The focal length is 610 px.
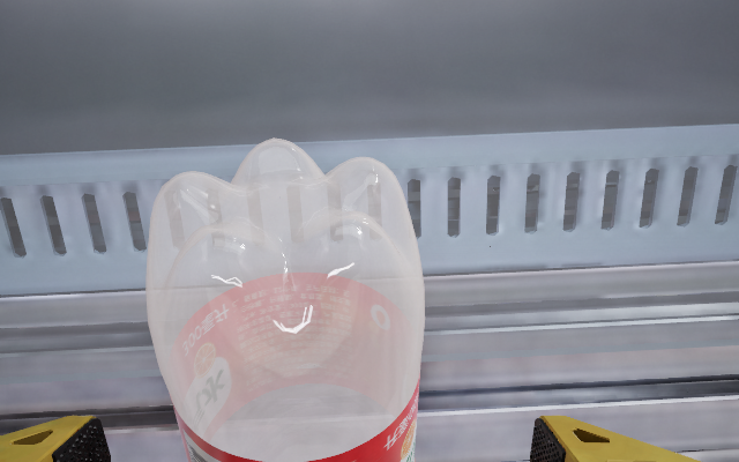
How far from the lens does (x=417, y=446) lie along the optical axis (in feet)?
0.654

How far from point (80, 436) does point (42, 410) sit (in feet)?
0.296

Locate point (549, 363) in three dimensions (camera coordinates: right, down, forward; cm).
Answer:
(5.6, 4.1, 18.9)

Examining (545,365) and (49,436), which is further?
(545,365)

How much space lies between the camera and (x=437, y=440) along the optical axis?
0.652 feet

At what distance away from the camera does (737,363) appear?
192 millimetres

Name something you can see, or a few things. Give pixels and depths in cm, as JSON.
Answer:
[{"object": "clear plastic bottle", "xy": [307, 358], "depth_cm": 10.4}]

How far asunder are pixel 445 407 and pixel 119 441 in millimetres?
105

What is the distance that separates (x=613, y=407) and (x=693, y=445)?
0.034 meters

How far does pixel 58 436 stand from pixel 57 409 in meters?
0.089

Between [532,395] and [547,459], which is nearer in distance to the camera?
[547,459]

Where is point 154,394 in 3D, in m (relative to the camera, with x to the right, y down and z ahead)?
(-0.066, 0.050, 0.187)

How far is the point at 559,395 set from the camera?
0.203 meters

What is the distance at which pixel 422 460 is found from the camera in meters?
0.201

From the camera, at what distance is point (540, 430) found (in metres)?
0.119

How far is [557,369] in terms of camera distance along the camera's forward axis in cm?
19.0

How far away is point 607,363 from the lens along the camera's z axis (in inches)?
7.49

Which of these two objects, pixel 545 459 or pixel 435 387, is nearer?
pixel 545 459
